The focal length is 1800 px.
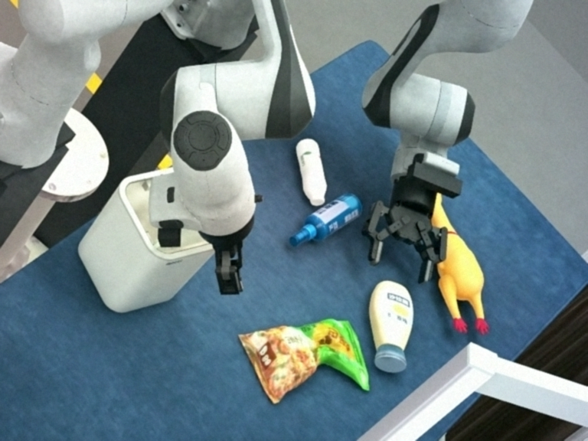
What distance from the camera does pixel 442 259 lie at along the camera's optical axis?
2949 mm

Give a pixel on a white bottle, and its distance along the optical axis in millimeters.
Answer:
[315, 194], 2953 millimeters

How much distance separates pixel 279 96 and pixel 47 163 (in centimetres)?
72.1

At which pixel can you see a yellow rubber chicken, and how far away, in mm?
(458, 260), 2981 mm

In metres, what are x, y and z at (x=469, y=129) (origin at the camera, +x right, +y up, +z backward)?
(0.285, 0.149, -2.918)

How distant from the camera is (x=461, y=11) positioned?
2.72 metres

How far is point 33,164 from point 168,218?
56.8cm

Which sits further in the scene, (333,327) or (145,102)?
(145,102)

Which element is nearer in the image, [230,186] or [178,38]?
[230,186]

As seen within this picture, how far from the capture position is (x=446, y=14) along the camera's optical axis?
2.75 metres

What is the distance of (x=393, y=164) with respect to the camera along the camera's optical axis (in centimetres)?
298.5

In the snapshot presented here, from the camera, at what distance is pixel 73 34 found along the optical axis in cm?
242.3

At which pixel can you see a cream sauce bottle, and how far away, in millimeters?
(392, 305), 2879 millimeters

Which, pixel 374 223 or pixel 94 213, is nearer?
pixel 374 223

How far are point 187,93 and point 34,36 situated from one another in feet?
1.27

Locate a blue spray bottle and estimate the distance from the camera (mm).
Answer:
(328,214), 2915 mm

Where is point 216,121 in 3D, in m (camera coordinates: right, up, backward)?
(-0.090, 0.115, -2.079)

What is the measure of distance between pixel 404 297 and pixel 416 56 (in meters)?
0.39

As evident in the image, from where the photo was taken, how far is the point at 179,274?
2620 mm

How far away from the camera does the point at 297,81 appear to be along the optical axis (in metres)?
2.14

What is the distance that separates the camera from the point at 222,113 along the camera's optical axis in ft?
7.01
